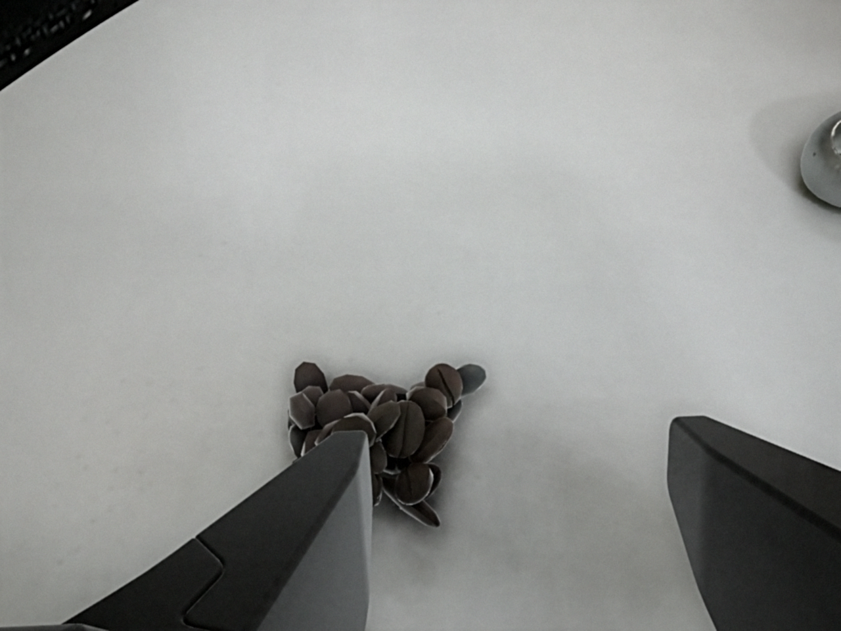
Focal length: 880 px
Operator: How far are the gripper fingertips from the spot at 443,436? Use cm.
Robot: 4.3 cm.
Operator: how far is the clump beans at 401,415 off the gripper centerline, left or right? Use cm.
Robot: 1.5 cm to the left.
Operator: I want to know the distance between the gripper fingertips and the spot at 384,388. Use cm.
Robot: 5.5 cm.
Operator: What is the separation between the fingertips and the spot at 58,6? Use cm.
Robot: 39.9 cm.
Operator: How much approach distance remains between the fingertips and the clump beans at 401,415? Use cm.
Robot: 3.7 cm.
